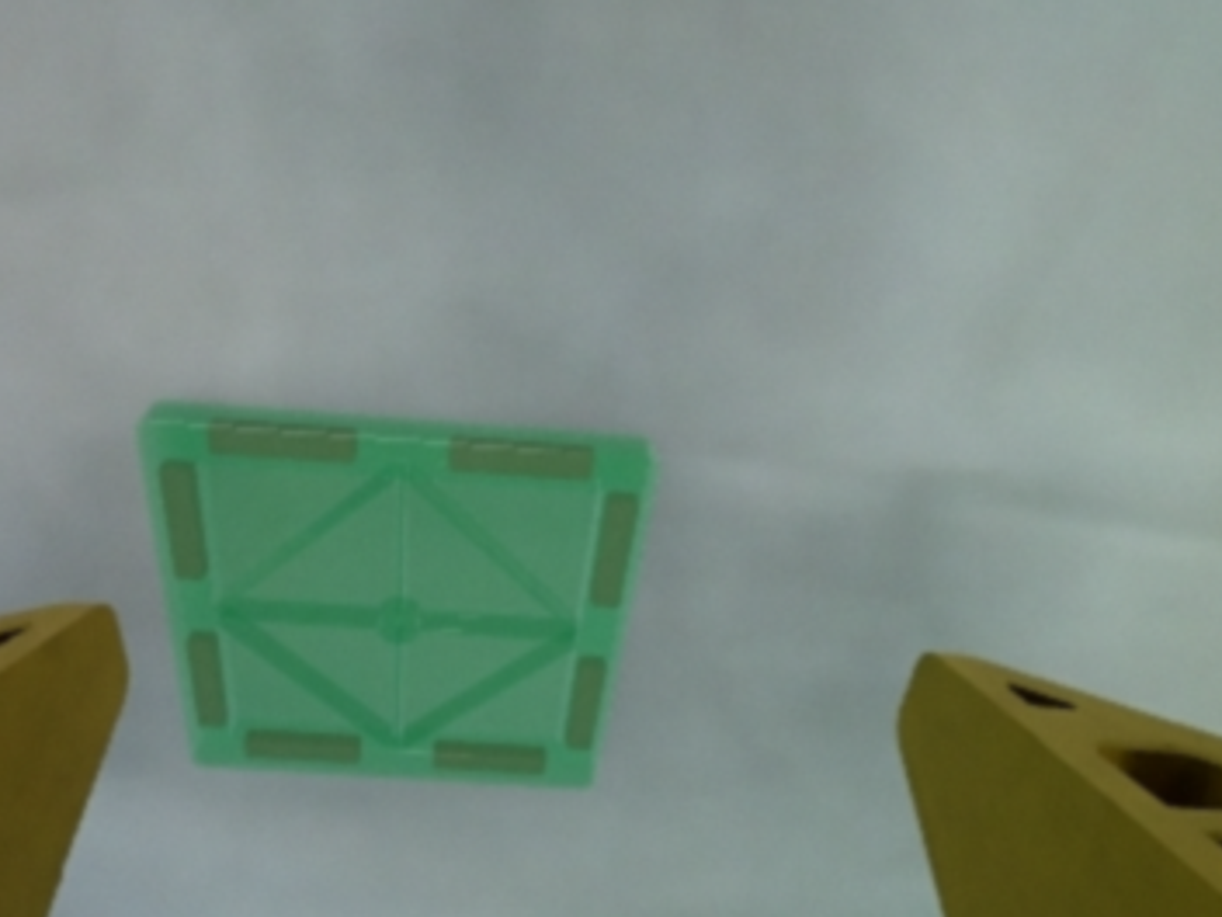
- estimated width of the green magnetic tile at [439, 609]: 74 millimeters
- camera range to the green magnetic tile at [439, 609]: 124 millimeters
